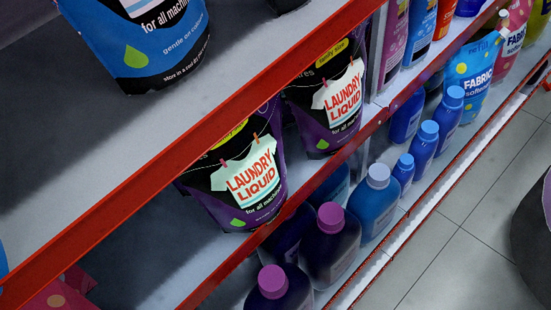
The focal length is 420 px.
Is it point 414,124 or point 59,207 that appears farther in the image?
point 414,124

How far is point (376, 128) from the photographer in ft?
2.771

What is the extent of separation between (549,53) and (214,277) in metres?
1.258

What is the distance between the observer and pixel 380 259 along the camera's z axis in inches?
52.79

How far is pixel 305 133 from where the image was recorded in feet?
2.344

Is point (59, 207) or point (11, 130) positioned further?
point (11, 130)

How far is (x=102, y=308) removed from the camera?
0.674 metres

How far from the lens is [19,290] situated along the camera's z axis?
37.9 centimetres

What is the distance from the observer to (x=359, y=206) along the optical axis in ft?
2.987

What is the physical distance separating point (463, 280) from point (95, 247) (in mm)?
1139

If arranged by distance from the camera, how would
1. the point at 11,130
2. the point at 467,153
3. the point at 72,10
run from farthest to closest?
the point at 467,153, the point at 11,130, the point at 72,10

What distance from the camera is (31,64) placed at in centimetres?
53.3

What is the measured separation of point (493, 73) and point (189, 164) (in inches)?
42.22

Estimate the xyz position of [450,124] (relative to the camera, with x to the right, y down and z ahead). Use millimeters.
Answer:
(426, -74, 1025)

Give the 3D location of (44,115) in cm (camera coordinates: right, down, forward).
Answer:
(-26.4, -4.5, 48.1)

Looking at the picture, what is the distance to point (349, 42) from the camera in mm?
636

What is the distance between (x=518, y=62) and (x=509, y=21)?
0.257 m
